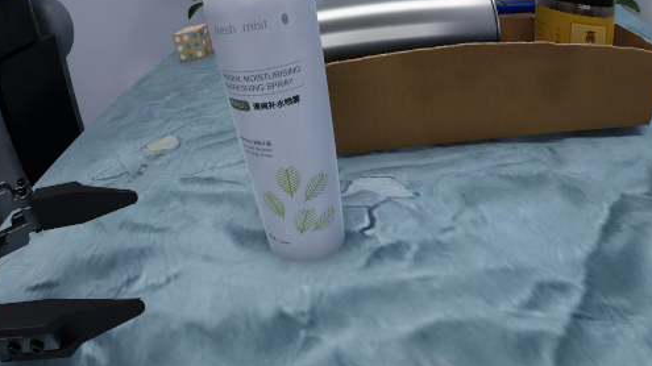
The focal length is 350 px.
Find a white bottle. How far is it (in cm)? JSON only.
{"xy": [281, 33], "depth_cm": 11.9}
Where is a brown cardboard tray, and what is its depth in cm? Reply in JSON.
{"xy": [412, 80], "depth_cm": 22.5}
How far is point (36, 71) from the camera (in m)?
0.45
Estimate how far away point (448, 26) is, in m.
0.21
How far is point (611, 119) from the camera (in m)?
0.21
